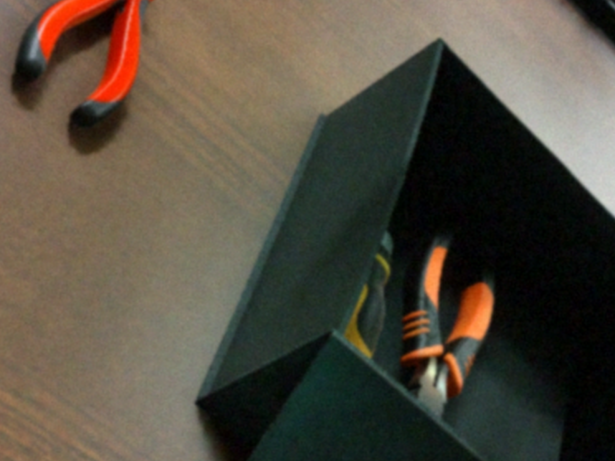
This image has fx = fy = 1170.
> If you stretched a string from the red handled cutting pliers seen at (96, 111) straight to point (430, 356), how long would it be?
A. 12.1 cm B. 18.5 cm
B. 18.5 cm
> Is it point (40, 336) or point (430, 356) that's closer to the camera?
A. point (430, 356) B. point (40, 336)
B. point (40, 336)
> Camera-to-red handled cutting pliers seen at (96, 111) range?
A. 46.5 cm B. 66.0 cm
A. 46.5 cm
